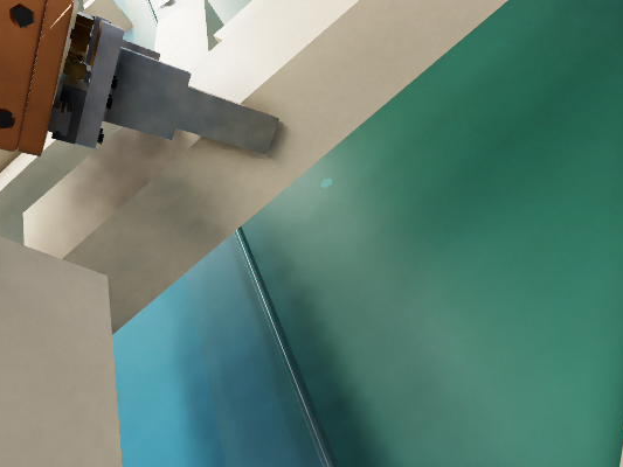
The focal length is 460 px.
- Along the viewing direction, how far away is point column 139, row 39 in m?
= 0.733
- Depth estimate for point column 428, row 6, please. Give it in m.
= 0.206
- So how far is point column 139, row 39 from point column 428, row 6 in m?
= 0.657
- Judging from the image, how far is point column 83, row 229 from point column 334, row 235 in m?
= 0.141
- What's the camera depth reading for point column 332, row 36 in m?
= 0.194
